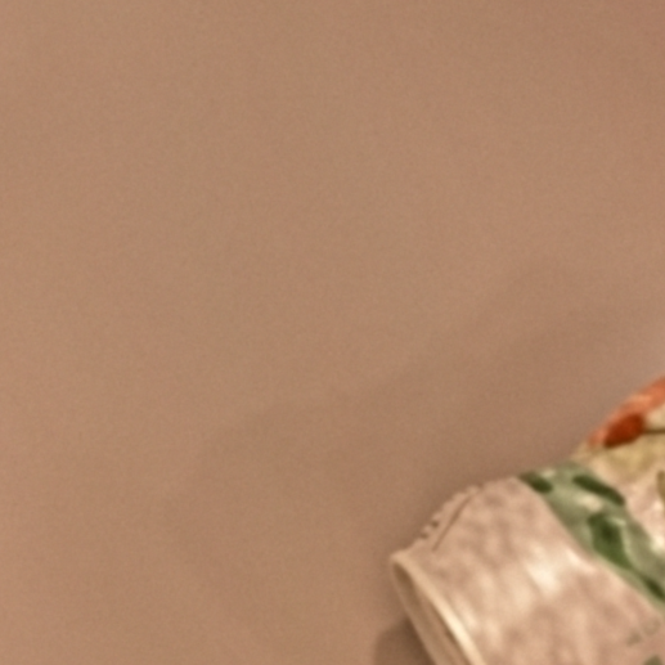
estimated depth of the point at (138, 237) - 73.6cm
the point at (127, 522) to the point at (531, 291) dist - 11.1cm
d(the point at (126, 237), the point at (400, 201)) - 6.7cm
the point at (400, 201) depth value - 73.6cm
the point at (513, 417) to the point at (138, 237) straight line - 10.2cm
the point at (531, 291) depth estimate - 72.7cm
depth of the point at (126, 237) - 73.6cm
